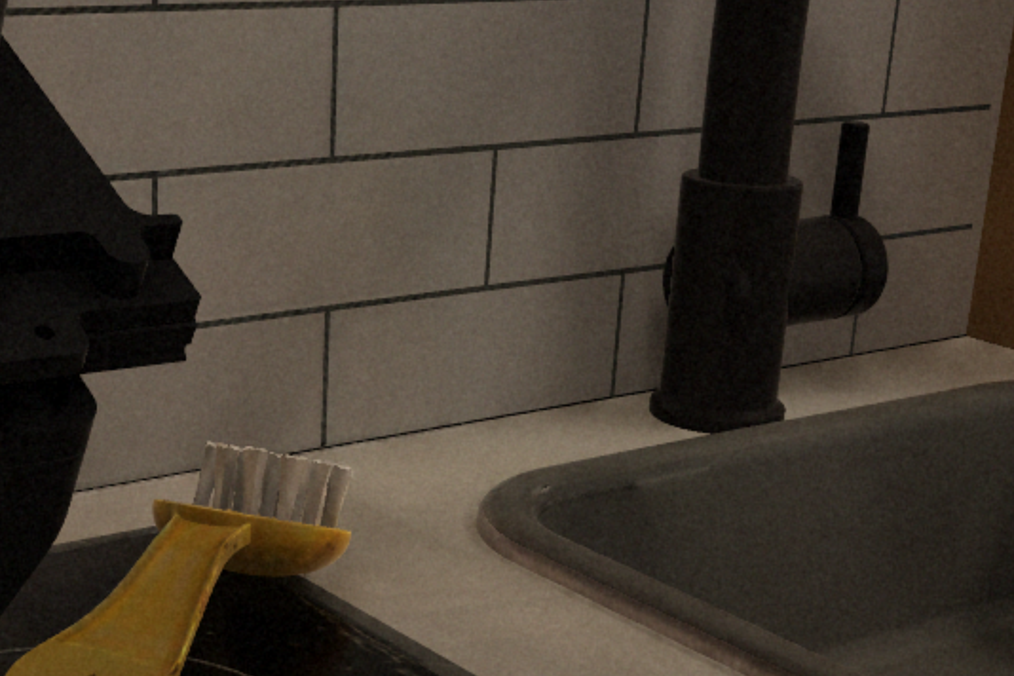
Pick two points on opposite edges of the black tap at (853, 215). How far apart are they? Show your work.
True span ≈ 5.3 cm
Edge pixels: (845, 121), (863, 313)
Span in pixels = √((863 − 845)² + (313 − 121)²) = 193 px
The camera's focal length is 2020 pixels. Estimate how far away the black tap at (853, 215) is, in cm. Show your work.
Depth = focal length × true span / span in pixels = 2020 × 5.3 / 193 = 55.5 cm
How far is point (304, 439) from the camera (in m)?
0.511
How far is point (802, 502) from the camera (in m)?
0.535
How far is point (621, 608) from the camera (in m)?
0.418
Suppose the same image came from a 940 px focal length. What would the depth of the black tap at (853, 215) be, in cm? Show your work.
Depth = focal length × true span / span in pixels = 940 × 5.3 / 193 = 25.8 cm
